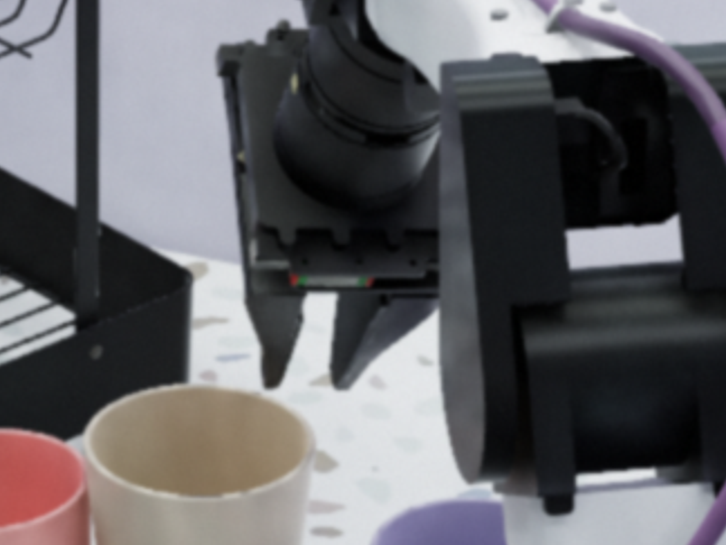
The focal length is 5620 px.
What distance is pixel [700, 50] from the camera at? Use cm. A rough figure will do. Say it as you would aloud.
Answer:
One hundred sixty-nine centimetres.
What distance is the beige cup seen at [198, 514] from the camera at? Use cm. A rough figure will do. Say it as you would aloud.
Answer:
Two hundred seven centimetres.
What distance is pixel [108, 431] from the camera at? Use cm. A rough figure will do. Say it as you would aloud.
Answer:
Two hundred thirteen centimetres.
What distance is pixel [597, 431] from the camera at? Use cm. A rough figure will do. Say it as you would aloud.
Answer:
One hundred sixty-seven centimetres.
